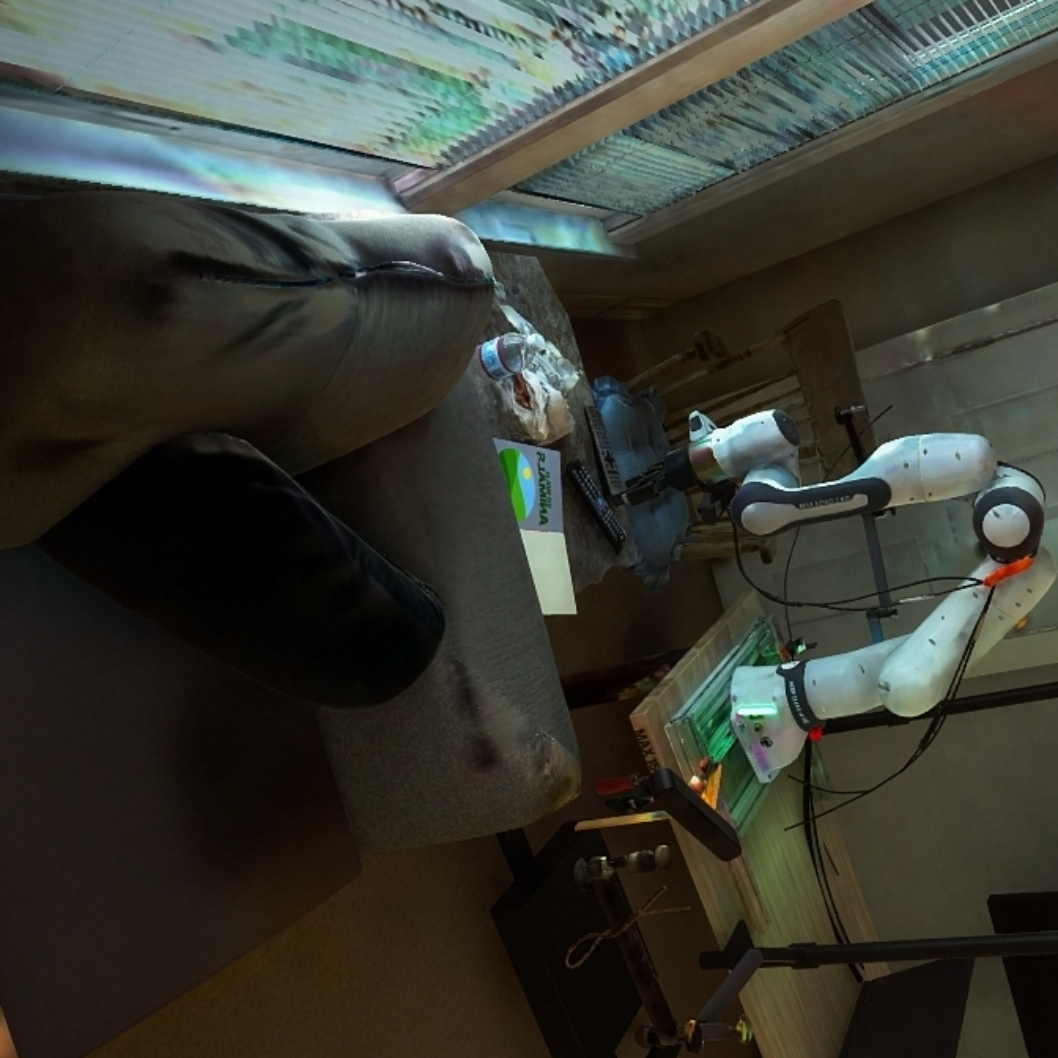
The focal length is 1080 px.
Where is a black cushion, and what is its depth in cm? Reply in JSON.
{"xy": [238, 597], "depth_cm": 119.8}
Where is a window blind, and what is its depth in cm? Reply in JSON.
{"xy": [625, 159], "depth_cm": 201.9}
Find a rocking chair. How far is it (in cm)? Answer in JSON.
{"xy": [830, 347], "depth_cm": 264.1}
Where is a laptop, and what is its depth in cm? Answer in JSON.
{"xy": [902, 1054], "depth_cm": 202.6}
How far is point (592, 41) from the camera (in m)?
1.509
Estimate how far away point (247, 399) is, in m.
1.159
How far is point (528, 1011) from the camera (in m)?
2.502
